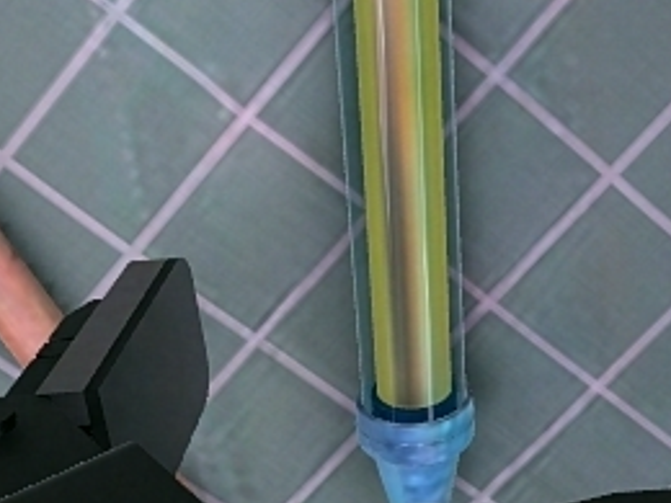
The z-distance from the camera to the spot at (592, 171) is 26.5 cm.
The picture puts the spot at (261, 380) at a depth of 29.8 cm.
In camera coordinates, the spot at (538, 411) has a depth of 29.3 cm.
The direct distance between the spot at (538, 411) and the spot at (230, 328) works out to 8.4 cm.
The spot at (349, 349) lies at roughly 29.2 cm from the camera.
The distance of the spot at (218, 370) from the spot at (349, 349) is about 3.5 cm.
